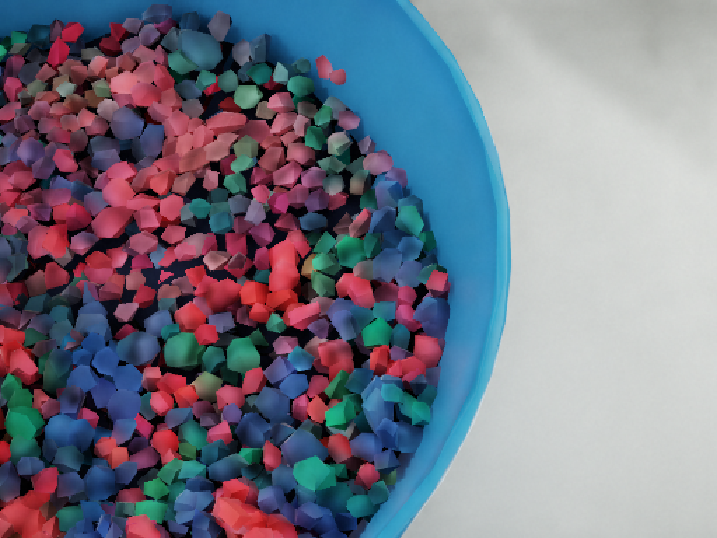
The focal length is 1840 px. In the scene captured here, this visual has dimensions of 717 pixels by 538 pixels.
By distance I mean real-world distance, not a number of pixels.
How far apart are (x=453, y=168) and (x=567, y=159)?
7.1 centimetres

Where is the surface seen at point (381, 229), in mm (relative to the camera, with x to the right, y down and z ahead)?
(5, -8, 359)

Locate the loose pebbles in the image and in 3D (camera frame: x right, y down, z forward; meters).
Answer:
[90,222], at (-0.054, -0.009, 0.372)

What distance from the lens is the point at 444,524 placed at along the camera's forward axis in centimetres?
37.6

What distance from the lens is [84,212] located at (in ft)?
1.22

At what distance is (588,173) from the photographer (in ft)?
1.36

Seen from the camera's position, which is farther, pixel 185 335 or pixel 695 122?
pixel 695 122

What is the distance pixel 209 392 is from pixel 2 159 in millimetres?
71

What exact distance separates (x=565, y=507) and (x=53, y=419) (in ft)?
0.35

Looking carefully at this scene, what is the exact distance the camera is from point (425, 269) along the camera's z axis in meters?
0.35

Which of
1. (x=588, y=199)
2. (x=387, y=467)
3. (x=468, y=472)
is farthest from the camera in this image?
(x=588, y=199)

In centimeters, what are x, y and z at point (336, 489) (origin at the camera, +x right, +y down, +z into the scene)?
(-0.4, 4.0, 33.2)

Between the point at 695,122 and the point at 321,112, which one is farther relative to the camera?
the point at 695,122

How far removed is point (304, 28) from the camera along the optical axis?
378 mm

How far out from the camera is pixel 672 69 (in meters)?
0.43

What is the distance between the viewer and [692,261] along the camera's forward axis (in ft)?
1.32

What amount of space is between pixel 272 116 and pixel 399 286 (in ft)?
0.17

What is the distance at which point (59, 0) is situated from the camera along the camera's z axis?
0.39 meters
